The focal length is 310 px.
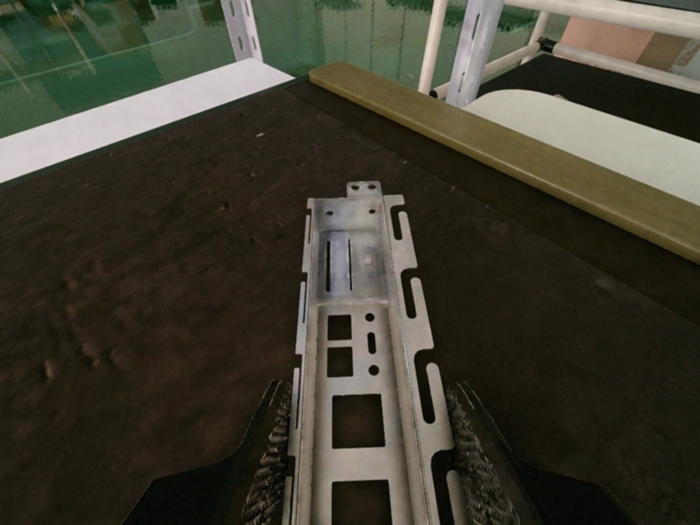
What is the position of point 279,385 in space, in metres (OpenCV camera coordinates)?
(-0.016, 0.028, 0.070)

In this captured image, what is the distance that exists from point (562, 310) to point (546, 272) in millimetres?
19

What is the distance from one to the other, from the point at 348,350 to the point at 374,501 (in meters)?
0.04

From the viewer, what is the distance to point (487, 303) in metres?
0.12

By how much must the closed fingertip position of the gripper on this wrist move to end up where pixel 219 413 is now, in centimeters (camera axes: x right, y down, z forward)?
(-4.6, 1.4, 2.2)

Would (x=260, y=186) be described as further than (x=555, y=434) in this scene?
Yes

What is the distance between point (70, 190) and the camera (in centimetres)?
17.0

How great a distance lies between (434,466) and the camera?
3.54 inches

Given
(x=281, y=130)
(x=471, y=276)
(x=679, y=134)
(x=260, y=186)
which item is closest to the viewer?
(x=471, y=276)

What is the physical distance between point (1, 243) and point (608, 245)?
0.926 feet

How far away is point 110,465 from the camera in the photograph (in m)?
0.09

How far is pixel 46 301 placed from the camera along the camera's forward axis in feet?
0.41

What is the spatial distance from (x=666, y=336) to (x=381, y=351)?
0.11 meters

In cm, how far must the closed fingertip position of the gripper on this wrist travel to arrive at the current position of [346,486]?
3.1

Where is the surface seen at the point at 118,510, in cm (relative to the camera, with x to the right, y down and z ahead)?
(-6.3, 6.8, 8.5)

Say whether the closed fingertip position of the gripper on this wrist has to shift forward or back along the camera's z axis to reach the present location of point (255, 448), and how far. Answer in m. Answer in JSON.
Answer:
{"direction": "back", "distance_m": 0.025}

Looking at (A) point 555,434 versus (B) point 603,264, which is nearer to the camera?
(A) point 555,434

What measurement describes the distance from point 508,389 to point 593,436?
0.03m

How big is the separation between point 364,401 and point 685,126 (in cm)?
102.3

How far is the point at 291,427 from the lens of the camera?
6.8cm

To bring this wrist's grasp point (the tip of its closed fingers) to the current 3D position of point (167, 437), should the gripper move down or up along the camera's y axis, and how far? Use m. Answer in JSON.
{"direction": "down", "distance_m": 0.019}

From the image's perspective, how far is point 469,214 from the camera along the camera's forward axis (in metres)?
0.15

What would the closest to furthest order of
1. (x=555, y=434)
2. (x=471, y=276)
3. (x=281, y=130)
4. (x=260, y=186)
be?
(x=555, y=434)
(x=471, y=276)
(x=260, y=186)
(x=281, y=130)

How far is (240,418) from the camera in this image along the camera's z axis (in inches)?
3.88

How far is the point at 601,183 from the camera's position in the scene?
0.16 meters

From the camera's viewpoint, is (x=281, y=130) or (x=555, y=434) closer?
(x=555, y=434)

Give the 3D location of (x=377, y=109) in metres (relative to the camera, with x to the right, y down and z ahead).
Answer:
(0.019, -0.107, 0.217)
